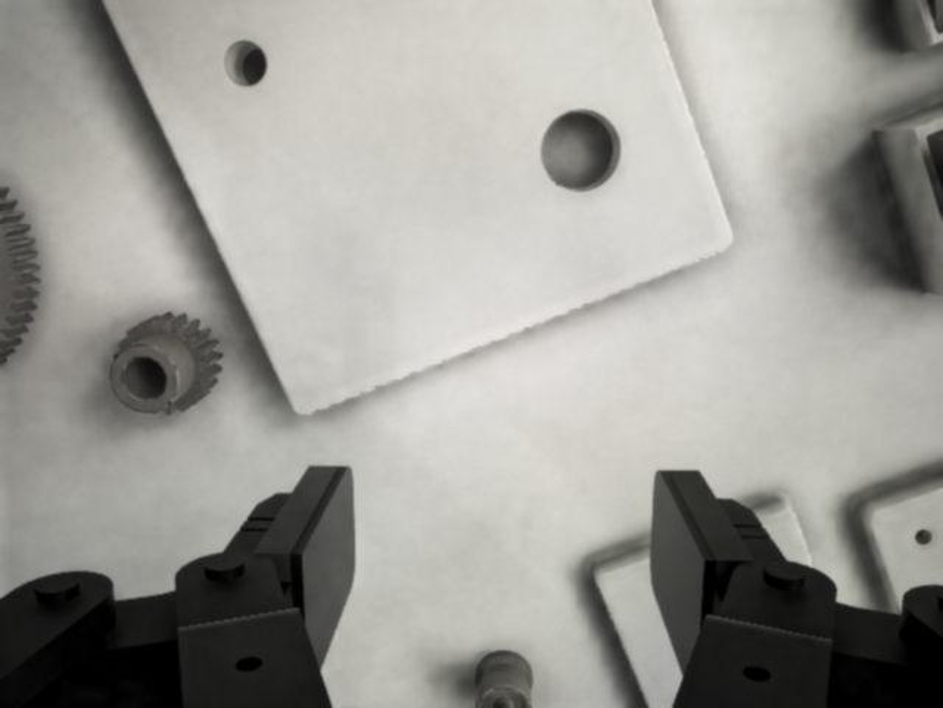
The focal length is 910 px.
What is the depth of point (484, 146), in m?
0.192
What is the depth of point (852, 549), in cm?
22.3
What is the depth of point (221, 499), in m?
0.227
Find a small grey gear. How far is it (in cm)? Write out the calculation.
Position in the image: (155, 350)
Edge pixels: (116, 395), (206, 339)
Apparent size = √((206 − 116)² + (395 − 339)²) = 106 px
Real size ≈ 2.5 cm
Depth = focal length × real size / apparent size = 910 × 2.5 / 106 = 21.5 cm
